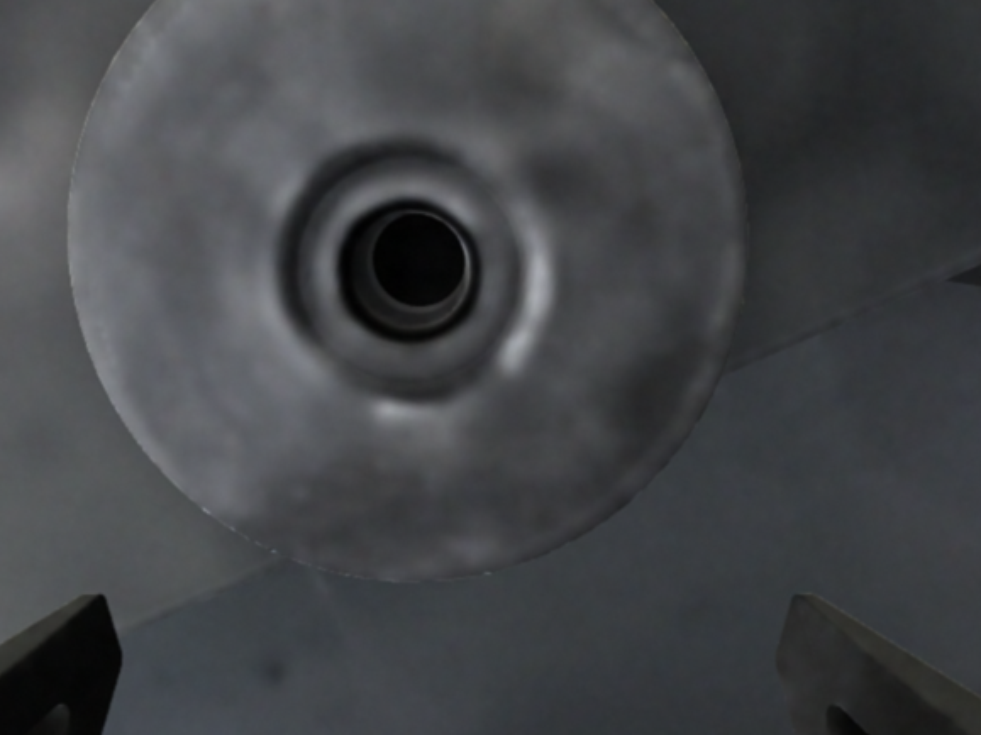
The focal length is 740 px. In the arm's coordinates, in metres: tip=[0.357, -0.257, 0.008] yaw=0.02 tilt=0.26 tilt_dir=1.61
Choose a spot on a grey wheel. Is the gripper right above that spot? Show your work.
Grey wheel: pixel (205, 334)
Spot straight below the gripper: (452, 493)
Error right in the image ≈ -0.035 m
Error up in the image ≈ 0.042 m
Image right, in the arm's axes = (cos(yaw), sin(yaw)) = (cos(0.02), sin(0.02)) = (1.000, 0.020)
Image up, in the arm's axes = (-sin(yaw), cos(yaw)) = (-0.020, 1.000)
Move = error right × image right + error up × image up = -0.035 × (1.000, 0.020) + 0.042 × (-0.020, 1.000) = (-0.036, 0.041) m
New position = tip + move = (0.357, -0.257) + (-0.036, 0.041) = (0.321, -0.216) m
Distance to move = √((-0.036)² + 0.041²) = 0.055 m
Lined up (within 0.02 m)? 0.055 ≥ 0.02, so no
